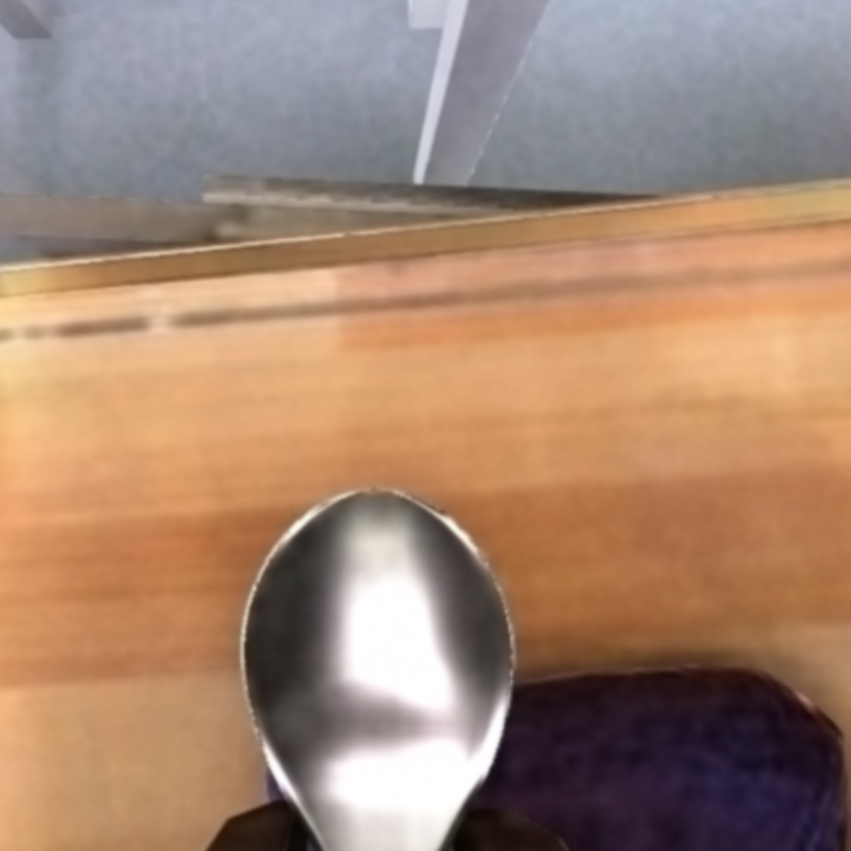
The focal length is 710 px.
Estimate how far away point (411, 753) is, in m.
0.083
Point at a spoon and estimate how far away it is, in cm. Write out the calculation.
Position in the image: (409, 737)
Edges: (263, 754), (496, 754)
Span in pixels = 496 - 263 = 233 px
True span: about 2.7 cm
Distance from the camera = focal length * true span / span in pixels = 710 * 2.7 / 233 = 8.2 cm
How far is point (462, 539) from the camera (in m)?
0.082
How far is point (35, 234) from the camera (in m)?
0.163
